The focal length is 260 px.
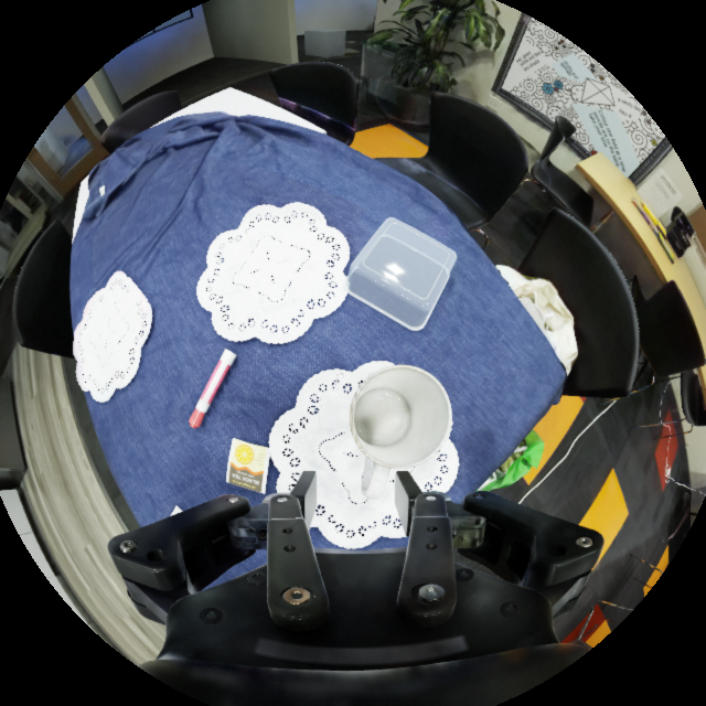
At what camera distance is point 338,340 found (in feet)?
1.175

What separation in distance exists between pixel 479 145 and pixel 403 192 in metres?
0.520

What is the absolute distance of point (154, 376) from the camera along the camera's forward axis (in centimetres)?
33.0

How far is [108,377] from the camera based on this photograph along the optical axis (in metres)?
0.319

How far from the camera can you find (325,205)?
1.379ft

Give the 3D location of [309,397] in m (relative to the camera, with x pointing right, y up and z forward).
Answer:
(-0.056, -0.058, 0.333)

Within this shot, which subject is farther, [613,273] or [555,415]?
[555,415]

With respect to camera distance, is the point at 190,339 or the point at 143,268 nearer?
the point at 190,339

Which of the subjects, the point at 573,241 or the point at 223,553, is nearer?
the point at 223,553

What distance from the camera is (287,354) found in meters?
0.348

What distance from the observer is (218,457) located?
0.309 m

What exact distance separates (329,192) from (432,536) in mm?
516

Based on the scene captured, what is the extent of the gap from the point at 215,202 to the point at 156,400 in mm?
391

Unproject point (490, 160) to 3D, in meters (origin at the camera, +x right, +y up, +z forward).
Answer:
(0.440, 0.616, 0.599)

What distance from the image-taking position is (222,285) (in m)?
0.368

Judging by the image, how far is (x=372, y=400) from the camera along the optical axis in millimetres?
331

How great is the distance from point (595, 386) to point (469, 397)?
0.425m
